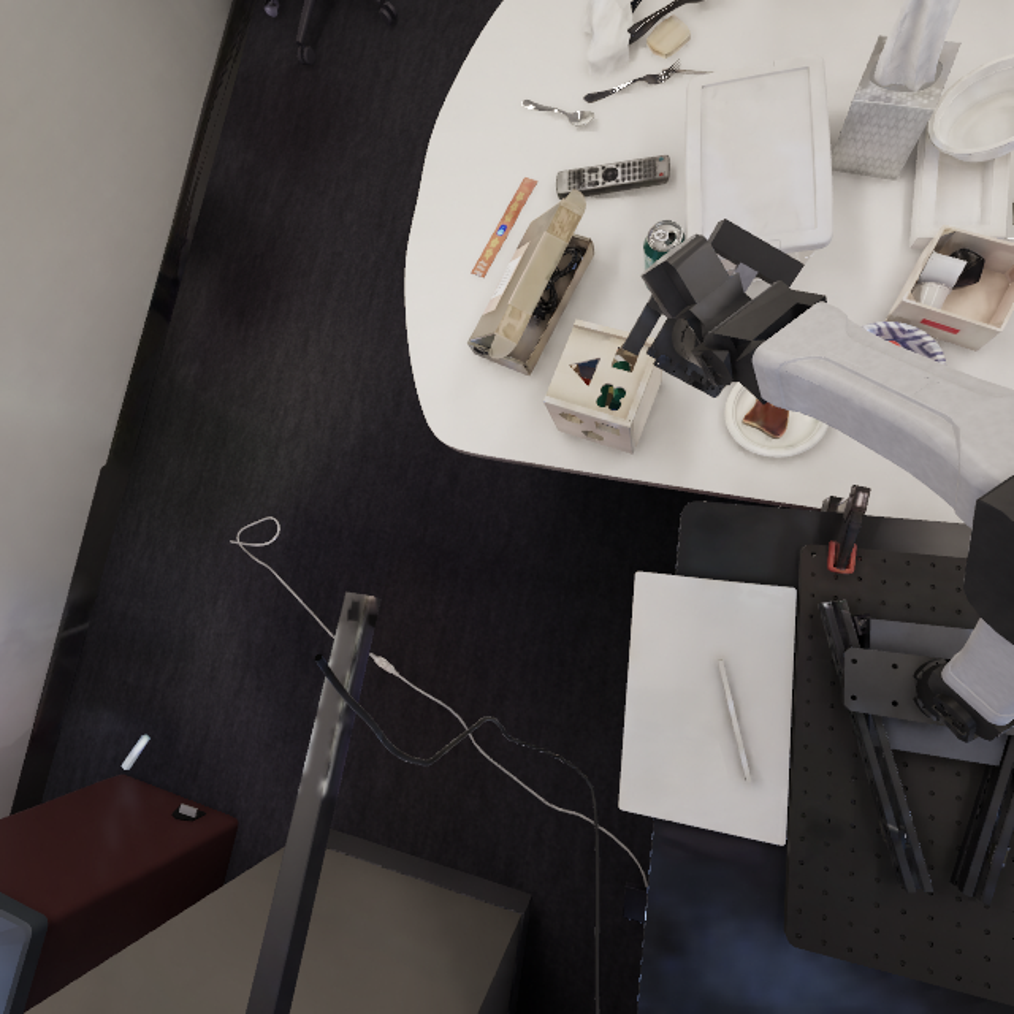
Looking at this picture, how long is the cardboard box @ column 515, row 327? 310mm
I'm wondering whether the cardboard box @ column 515, row 327 is less wide than 190mm. Return a boolean. true
In the real world, how long is the white slab @ column 682, row 667? 301mm
Looking at this photo, is the white plate @ column 735, row 404 or the white slab @ column 682, row 667 farther from where the picture was taken? the white plate
